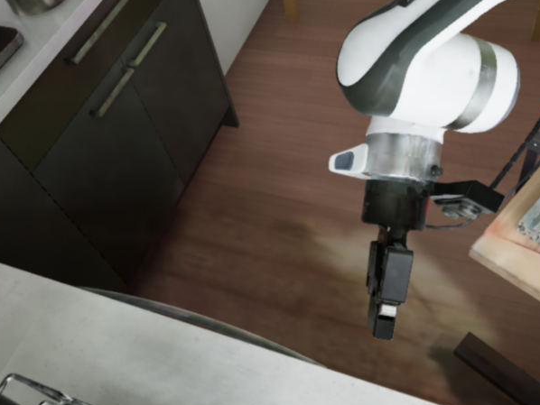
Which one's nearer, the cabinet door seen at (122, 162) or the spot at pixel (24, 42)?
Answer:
spot at pixel (24, 42)
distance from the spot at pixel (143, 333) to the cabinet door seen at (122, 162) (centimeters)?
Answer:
88
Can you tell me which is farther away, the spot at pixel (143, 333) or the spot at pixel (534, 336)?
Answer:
spot at pixel (534, 336)
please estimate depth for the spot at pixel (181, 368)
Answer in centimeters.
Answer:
68
